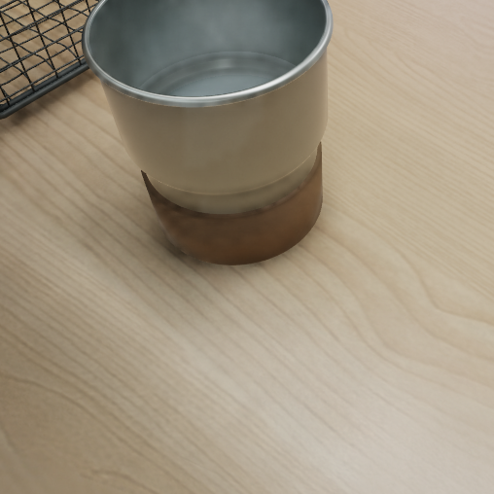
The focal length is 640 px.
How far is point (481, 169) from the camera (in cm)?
27.3
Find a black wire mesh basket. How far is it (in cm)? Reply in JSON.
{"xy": [12, 109], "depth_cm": 28.6}
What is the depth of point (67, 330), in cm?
22.6
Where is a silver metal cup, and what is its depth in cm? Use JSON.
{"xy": [226, 58], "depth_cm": 25.1}
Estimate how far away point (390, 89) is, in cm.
30.6
